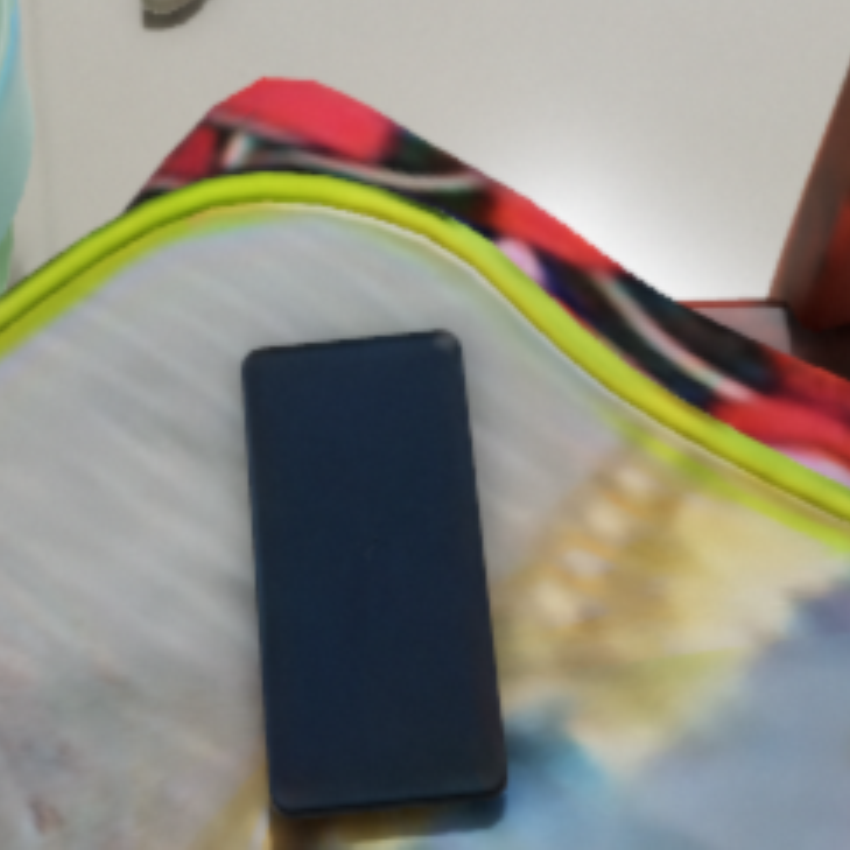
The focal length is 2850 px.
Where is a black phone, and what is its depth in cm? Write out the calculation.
Pixel: (407, 736)
Edges: (344, 340), (391, 810)
Size in pixels = √((391 − 344)² + (810 − 340)²) = 472 px
Real size ≈ 15.4 cm
Depth = focal length × real size / size in pixels = 2850 × 15.4 / 472 = 93.0 cm
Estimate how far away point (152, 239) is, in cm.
95.3
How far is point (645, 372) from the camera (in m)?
0.93
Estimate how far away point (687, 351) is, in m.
0.93
